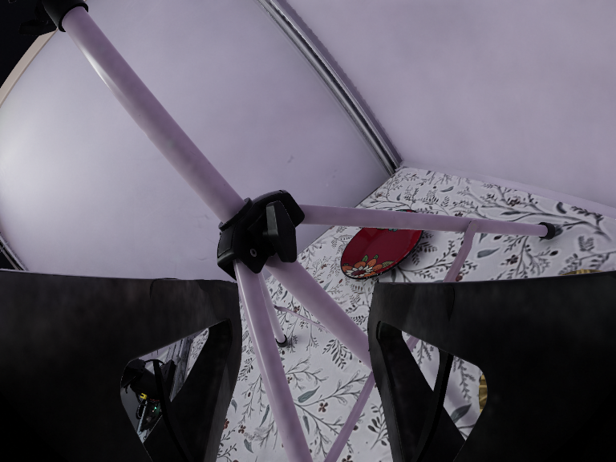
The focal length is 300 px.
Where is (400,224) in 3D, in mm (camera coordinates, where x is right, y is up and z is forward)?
(65, 5, 203)

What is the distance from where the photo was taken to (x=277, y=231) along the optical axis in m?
0.153

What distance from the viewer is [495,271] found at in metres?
0.298

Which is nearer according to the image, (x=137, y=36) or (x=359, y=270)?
(x=359, y=270)

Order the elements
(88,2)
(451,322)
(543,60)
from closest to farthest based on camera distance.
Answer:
(451,322)
(543,60)
(88,2)

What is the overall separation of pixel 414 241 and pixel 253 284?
12.71 inches

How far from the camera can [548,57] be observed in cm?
19.5

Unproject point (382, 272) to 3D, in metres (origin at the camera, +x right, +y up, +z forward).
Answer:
(0.103, -0.057, 0.406)

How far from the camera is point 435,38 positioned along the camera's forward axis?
1.059 feet

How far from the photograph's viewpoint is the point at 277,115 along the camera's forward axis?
657 mm

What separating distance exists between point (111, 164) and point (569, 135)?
860 millimetres

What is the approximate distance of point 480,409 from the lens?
170mm

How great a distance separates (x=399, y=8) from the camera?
1.079 ft

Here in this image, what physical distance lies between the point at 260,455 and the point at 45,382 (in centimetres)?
38.9

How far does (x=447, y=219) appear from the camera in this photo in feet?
0.702

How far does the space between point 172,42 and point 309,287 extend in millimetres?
677

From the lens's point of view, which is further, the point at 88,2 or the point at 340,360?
the point at 88,2
